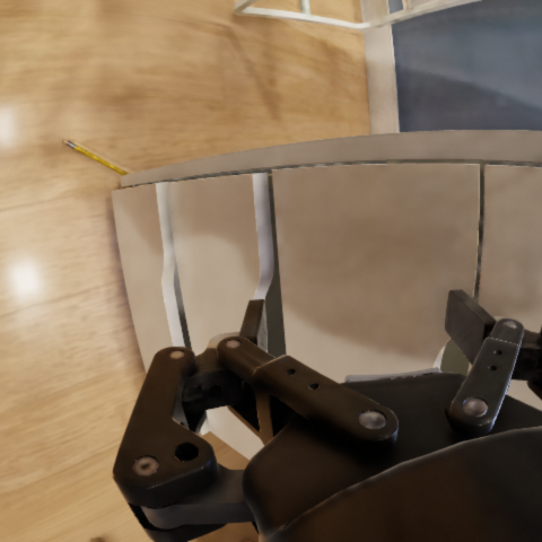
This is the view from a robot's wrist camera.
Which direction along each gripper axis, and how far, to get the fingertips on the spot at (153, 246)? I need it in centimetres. 18.9 cm left, 2.4 cm down and 21.1 cm forward
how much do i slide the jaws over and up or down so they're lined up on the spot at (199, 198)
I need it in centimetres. 11.6 cm left and 3.4 cm up
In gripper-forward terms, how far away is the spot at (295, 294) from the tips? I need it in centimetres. 9.1 cm
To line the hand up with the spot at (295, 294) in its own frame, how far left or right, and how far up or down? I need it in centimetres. 2.9 cm left and 3.2 cm down
